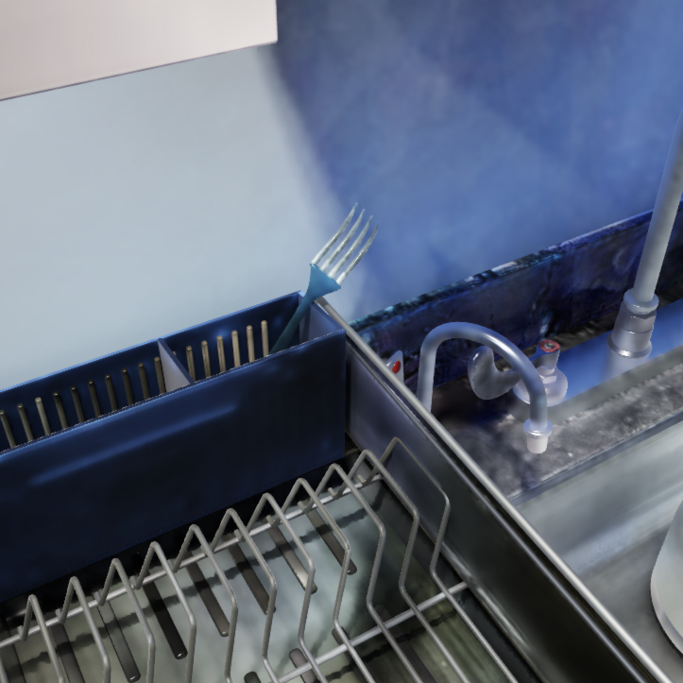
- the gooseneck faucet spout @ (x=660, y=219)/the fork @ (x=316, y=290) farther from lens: the gooseneck faucet spout
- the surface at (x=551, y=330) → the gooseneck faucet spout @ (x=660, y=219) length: 16.0 cm
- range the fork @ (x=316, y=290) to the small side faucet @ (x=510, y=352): 12.8 cm
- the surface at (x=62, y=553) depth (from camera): 51.9 cm
